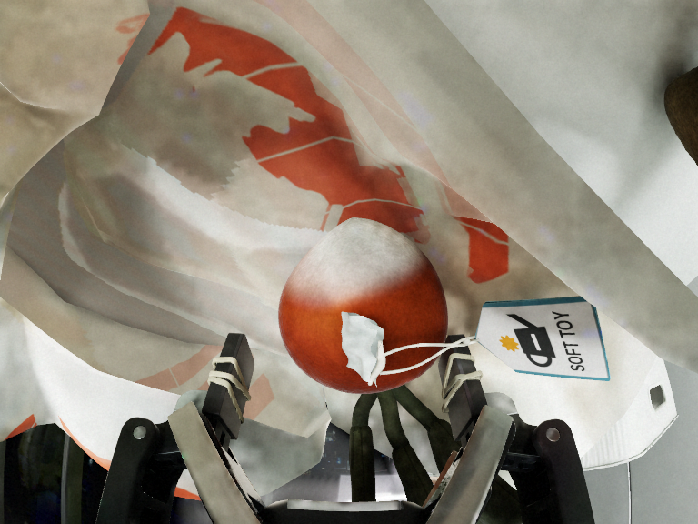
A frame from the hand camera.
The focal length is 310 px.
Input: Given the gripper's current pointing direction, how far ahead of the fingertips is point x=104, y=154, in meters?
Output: 0.016 m
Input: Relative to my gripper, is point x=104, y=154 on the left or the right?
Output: Left
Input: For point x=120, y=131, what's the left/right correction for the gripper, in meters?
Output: Left: 0.087 m
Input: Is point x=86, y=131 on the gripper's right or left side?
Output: Left
